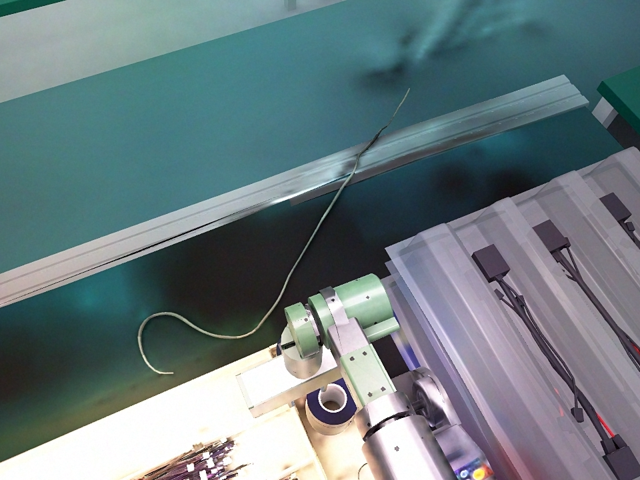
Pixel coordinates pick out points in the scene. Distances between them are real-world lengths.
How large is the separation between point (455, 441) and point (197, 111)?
1.082 m

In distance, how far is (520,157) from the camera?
1.242 m

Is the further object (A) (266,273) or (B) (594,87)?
(B) (594,87)

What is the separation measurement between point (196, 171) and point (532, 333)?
92.3 cm

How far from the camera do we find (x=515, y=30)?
1.705 meters

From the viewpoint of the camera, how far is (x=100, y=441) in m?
0.923

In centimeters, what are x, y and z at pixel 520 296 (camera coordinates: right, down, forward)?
(30.7, 8.6, 83.2)

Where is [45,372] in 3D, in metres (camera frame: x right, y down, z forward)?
(-0.477, 0.230, 0.981)

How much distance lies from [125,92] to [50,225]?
17.08 inches

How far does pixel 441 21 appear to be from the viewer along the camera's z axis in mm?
1711

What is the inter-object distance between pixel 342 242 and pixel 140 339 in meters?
0.424

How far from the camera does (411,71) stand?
1.604 metres

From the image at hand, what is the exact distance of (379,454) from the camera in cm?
43.2

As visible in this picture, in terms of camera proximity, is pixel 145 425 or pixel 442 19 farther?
pixel 442 19

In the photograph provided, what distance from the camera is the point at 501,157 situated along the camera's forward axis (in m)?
1.240

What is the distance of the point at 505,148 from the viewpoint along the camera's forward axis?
49.33 inches

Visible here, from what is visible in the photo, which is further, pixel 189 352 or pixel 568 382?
pixel 189 352
